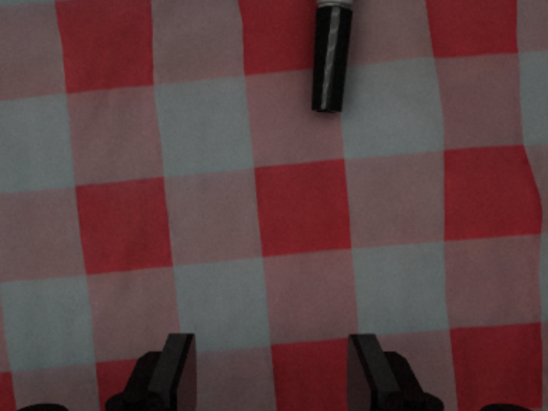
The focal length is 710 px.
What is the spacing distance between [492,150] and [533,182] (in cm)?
2.3

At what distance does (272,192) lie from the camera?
0.322 metres

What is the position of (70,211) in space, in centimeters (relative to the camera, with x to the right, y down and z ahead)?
(-9.3, 0.3, 32.0)

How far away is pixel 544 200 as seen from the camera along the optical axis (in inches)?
12.69

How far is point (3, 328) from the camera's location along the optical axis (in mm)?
323

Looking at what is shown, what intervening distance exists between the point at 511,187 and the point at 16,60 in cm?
22.9

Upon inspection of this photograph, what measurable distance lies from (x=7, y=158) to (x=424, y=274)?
7.73 inches

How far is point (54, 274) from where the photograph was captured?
322 millimetres

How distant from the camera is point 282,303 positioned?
324 millimetres

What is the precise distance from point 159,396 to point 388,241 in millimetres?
192

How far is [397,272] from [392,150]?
2.19 inches

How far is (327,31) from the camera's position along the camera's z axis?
0.303 metres

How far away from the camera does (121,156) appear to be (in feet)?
1.048

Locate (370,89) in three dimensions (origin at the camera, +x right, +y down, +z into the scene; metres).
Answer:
(0.043, -0.051, 0.319)

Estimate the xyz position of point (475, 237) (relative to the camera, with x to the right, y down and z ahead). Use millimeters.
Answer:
(91, 15, 323)

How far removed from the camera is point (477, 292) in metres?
0.325

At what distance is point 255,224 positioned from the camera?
0.322 meters
